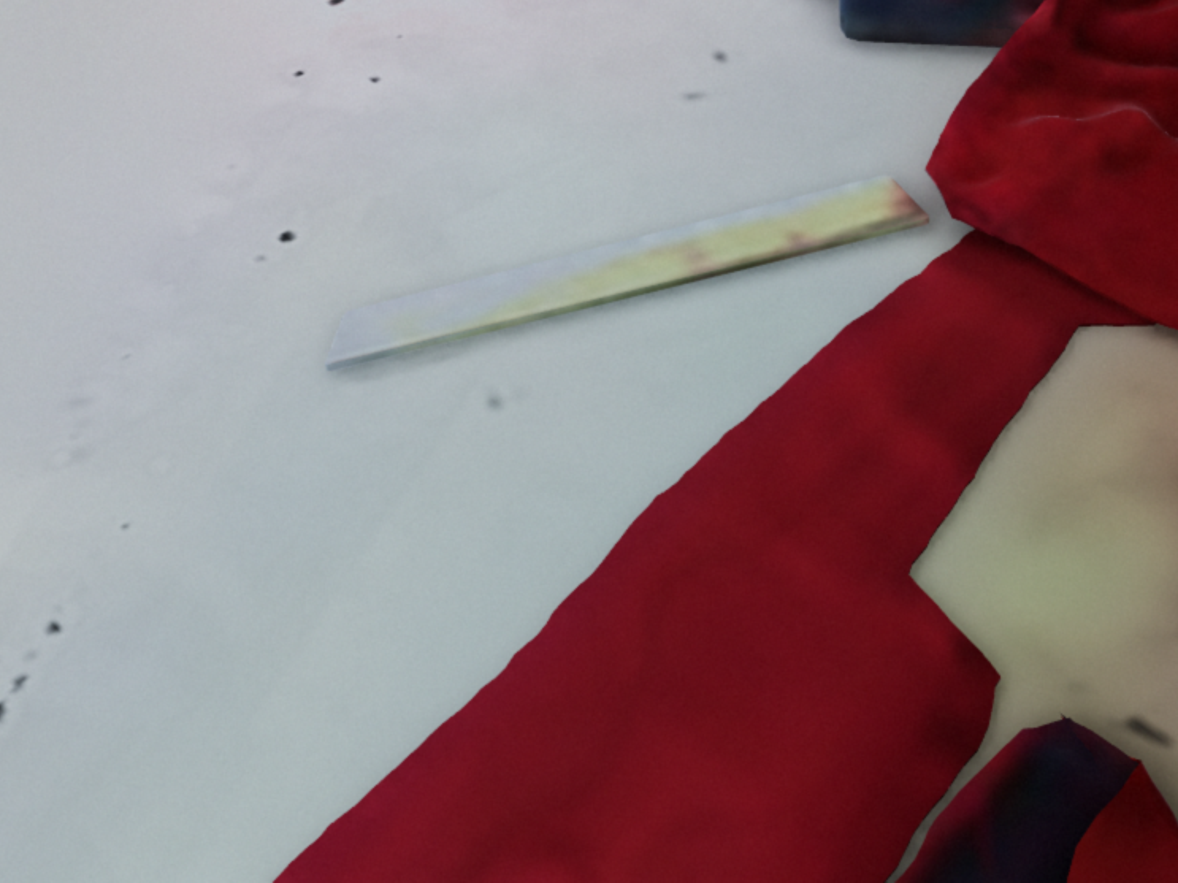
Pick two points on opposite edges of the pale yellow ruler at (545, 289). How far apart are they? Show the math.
Physical size ≈ 25.9 cm
Edge pixels: (333, 342), (912, 198)
Size in pixels = √((912 - 333)² + (342 - 198)²) = 597 px
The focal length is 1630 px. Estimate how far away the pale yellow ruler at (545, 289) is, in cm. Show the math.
Distance from the camera = focal length × physical size / size in pixels = 1630 × 25.9 / 597 = 70.7 cm
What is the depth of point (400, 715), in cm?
53.1
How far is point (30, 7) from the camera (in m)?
0.847
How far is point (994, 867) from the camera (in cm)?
48.8
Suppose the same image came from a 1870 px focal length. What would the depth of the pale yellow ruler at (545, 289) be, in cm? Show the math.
Distance from the camera = focal length × physical size / size in pixels = 1870 × 25.9 / 597 = 81.1 cm
